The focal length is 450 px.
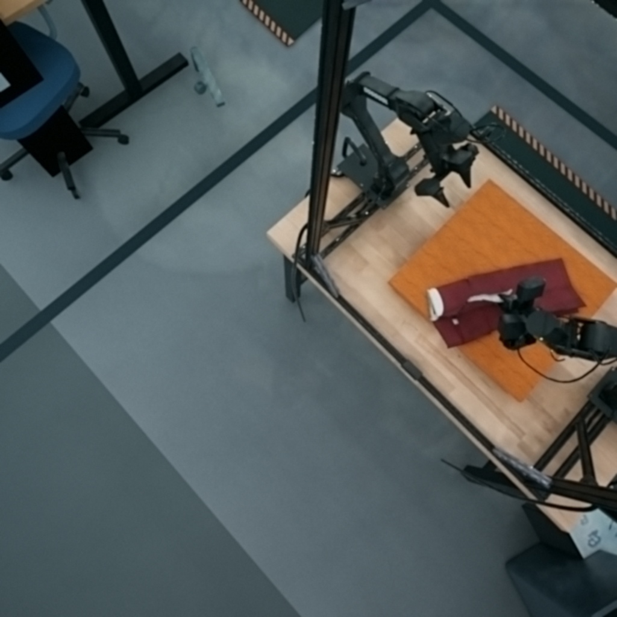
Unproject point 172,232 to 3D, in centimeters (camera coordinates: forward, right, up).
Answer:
(221.3, -66.3, 36.9)

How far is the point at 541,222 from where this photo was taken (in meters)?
1.378

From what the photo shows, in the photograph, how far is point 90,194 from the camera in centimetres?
224.9

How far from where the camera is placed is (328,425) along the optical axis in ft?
6.588

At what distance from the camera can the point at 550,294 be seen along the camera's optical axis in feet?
4.273

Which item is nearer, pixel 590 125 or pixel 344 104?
pixel 344 104

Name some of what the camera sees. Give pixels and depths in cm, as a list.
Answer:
- board [477, 238]: 135.7 cm

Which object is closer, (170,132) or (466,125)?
(466,125)

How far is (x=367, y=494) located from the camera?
1.942 metres

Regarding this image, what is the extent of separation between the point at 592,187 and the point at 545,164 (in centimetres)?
26.8

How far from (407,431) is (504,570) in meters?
0.673

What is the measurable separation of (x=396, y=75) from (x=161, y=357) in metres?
1.944

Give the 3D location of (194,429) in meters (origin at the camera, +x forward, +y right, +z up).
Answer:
(1.985, -0.498, -0.529)

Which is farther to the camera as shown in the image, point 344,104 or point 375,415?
point 375,415

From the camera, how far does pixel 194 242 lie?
220.4cm

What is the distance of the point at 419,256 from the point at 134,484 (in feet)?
4.955

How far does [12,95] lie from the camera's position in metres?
1.804

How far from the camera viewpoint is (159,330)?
6.856 ft
